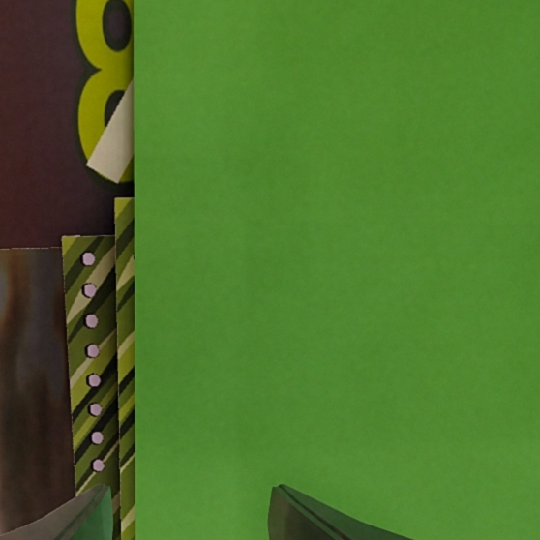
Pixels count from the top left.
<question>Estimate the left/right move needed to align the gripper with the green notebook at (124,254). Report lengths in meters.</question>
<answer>left 0.015 meters</answer>
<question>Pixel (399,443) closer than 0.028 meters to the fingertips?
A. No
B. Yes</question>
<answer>A</answer>
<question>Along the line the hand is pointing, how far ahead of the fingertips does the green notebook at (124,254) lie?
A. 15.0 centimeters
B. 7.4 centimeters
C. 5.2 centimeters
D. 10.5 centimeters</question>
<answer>C</answer>
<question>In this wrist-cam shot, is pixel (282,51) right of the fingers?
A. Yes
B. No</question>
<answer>A</answer>
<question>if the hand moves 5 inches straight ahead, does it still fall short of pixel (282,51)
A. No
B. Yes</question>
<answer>A</answer>
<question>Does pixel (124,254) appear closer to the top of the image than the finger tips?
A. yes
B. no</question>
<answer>A</answer>
